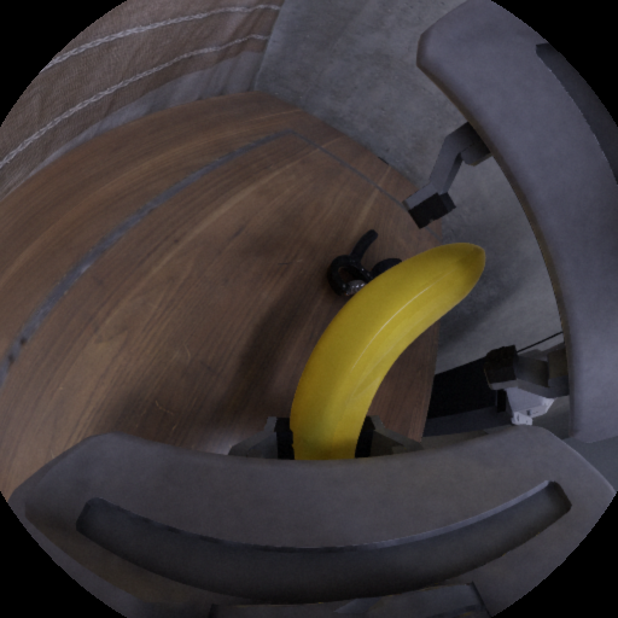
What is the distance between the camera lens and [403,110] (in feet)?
1.703

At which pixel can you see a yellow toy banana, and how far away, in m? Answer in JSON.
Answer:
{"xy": [406, 289], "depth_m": 0.099}

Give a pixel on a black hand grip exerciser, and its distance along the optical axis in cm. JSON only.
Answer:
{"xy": [363, 244], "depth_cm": 36.2}

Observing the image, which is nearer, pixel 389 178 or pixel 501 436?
pixel 501 436

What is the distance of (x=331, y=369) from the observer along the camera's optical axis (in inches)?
3.87

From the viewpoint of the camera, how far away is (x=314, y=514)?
4.9 centimetres

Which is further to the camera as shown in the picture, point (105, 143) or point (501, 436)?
point (105, 143)

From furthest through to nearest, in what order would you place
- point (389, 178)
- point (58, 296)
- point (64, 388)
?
point (389, 178)
point (58, 296)
point (64, 388)

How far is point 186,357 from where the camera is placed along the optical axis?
0.211 metres

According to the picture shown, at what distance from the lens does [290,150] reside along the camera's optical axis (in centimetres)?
45.0

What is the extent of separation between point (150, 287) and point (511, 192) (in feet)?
3.022

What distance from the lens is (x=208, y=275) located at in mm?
256

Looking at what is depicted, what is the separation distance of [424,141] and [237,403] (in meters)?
0.800

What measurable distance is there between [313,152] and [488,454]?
591 mm

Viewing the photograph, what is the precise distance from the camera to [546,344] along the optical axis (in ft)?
2.640

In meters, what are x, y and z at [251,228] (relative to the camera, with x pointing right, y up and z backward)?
(-0.076, 0.107, -0.311)

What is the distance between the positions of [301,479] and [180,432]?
0.557ft

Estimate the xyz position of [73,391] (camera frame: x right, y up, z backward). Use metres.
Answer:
(-0.216, -0.076, -0.143)

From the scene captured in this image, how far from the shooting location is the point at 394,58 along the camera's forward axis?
0.404 m
